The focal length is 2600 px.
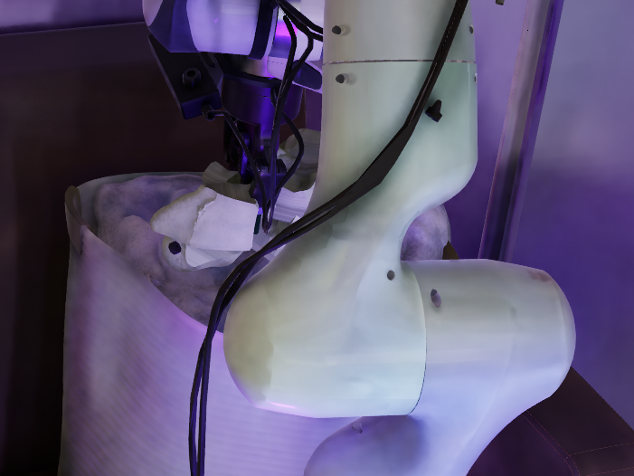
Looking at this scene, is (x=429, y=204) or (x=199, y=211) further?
(x=199, y=211)

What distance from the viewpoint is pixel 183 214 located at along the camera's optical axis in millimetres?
2474

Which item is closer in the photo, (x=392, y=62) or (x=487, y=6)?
(x=392, y=62)

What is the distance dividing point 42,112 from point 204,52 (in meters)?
0.40

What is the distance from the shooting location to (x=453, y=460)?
185.0cm

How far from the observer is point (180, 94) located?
2.36 metres

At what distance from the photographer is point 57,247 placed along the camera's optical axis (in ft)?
9.17

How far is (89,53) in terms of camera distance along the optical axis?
112.08 inches

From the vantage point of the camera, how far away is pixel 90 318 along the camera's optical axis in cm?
260.5

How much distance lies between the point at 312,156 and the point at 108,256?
0.744 ft

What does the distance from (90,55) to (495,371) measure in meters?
1.13

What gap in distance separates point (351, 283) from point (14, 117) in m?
1.04

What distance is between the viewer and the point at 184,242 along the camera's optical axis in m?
2.47

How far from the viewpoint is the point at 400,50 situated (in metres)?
1.80

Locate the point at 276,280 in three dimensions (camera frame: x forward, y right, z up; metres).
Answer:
(1.802, -0.028, -0.029)

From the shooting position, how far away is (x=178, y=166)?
112.37 inches

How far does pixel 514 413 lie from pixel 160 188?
0.97 m

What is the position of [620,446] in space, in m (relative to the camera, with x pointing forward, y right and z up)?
(2.586, 0.302, -0.207)

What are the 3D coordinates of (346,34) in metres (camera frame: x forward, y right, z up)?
(1.813, 0.021, 0.141)

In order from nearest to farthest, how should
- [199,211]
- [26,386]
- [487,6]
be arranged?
1. [199,211]
2. [26,386]
3. [487,6]

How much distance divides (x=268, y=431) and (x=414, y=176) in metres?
0.73

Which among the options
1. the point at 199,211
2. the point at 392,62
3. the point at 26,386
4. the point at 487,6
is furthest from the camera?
the point at 487,6
